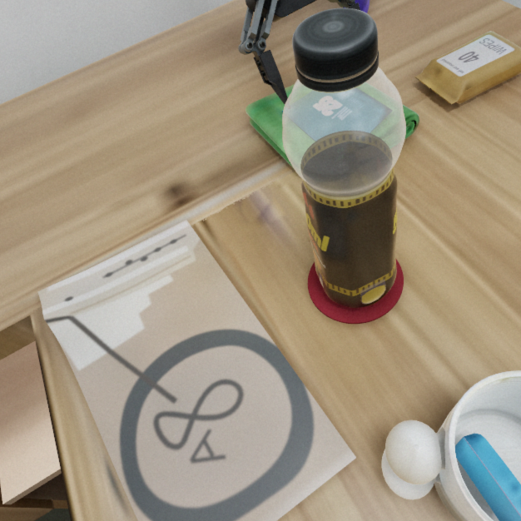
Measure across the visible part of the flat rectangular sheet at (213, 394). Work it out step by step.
True span ~ 16.7 cm
Edges: (105, 446), (286, 359)
Apparent span = sqrt((286 - 105)**2 + (446 - 359)**2) = 201 px
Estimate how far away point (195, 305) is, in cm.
39.0
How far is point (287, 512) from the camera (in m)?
0.288
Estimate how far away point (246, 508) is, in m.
0.293
